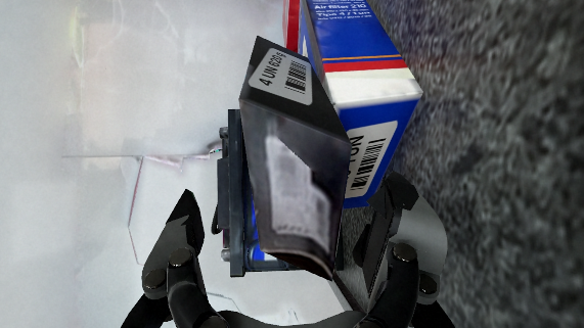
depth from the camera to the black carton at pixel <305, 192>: 146 millimeters
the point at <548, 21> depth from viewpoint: 94 millimeters
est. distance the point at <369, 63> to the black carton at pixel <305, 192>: 98 millimeters
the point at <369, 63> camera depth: 185 millimeters
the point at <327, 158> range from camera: 129 millimeters
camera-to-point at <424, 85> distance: 169 millimeters
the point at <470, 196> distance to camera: 133 millimeters
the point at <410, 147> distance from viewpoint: 189 millimeters
